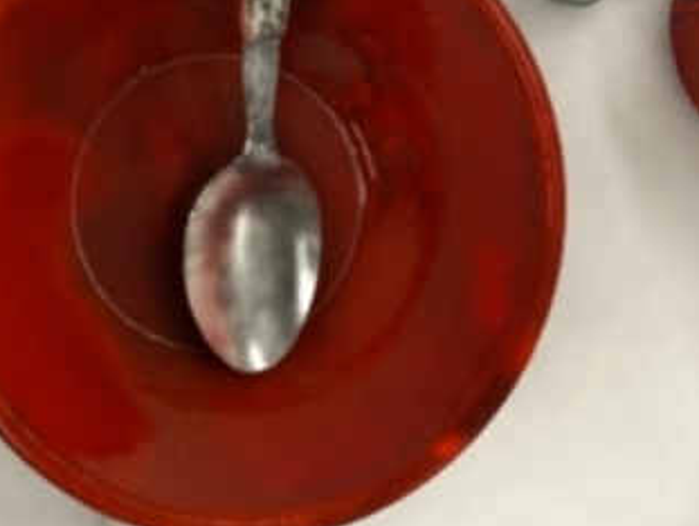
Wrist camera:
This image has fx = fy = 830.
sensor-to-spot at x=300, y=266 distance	23.9 cm.
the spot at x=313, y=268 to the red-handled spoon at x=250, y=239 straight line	2.1 cm.
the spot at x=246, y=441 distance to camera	22.1 cm.
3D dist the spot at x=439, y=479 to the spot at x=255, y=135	14.7 cm.
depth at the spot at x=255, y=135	21.4 cm.
